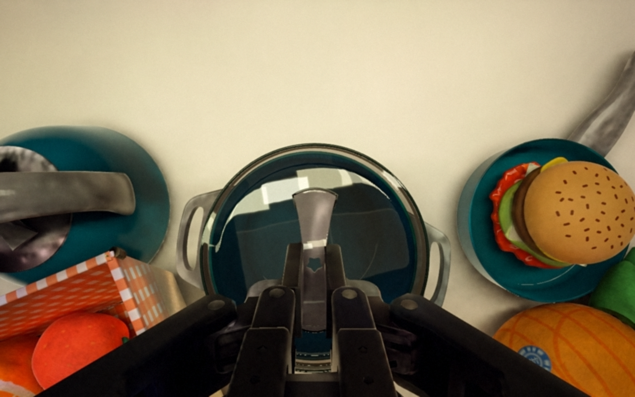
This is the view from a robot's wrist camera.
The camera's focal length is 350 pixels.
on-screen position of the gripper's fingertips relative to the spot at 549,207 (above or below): Below.
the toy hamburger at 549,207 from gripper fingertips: 14.9 cm.
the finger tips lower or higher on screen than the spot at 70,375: Higher.
